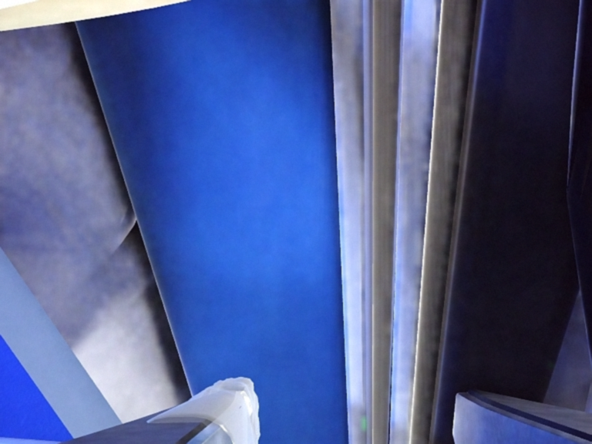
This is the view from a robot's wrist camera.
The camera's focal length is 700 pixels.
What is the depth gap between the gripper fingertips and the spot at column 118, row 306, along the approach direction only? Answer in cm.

2.4 cm

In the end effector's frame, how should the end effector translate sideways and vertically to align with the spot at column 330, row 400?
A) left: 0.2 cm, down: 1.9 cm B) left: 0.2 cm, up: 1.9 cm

A

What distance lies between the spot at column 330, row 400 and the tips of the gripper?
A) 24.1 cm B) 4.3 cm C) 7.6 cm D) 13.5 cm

B

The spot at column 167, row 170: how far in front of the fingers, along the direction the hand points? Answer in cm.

1.0 cm

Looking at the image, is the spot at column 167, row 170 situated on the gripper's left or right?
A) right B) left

B

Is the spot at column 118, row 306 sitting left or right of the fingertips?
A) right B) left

B

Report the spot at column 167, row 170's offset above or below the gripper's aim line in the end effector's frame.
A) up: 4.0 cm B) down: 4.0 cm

A

